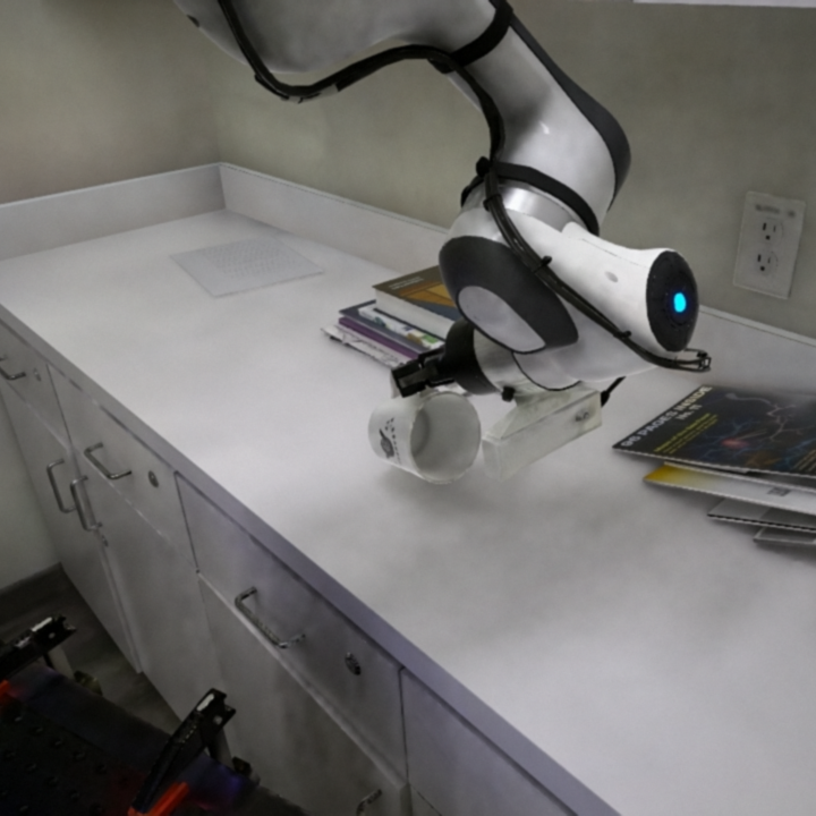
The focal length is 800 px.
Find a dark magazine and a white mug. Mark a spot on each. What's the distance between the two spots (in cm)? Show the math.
Dark magazine: at (693, 424), depth ~ 95.2 cm
White mug: at (396, 434), depth ~ 80.4 cm
Gap across the image ~ 34.1 cm
Depth gap = 95.2 - 80.4 = 14.8 cm
Straight-line distance = sqrt(gap across the image**2 + depth gap**2) = sqrt(34.1**2 + 14.8**2) = 37.2 cm
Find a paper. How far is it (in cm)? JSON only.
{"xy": [262, 264], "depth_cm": 154.2}
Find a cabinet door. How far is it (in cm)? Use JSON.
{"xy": [54, 472], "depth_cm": 153.9}
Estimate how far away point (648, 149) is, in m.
1.031
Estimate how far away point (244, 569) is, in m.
0.945
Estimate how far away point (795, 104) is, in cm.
87.8
